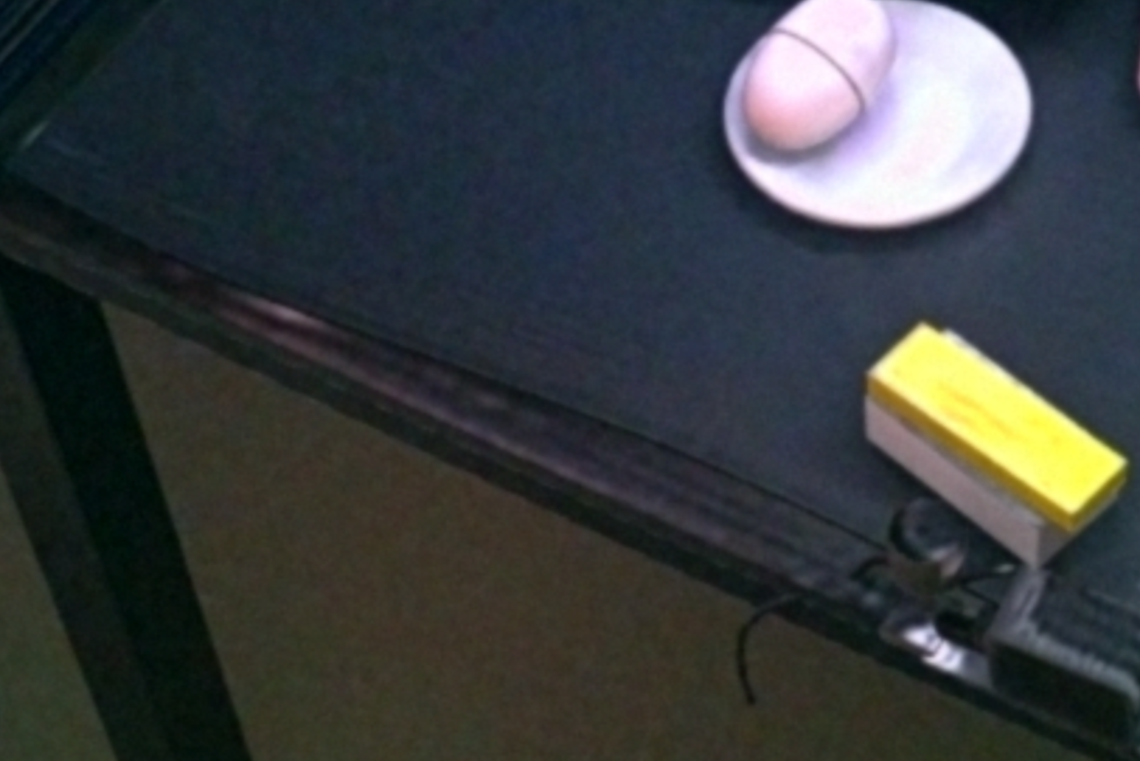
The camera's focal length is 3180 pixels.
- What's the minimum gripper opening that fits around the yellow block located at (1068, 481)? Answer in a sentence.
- It measures about 1.1 inches.
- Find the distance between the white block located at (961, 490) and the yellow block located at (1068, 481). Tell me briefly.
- Somewhere around 1.5 inches.
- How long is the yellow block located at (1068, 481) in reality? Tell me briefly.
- 3.1 inches, roughly.
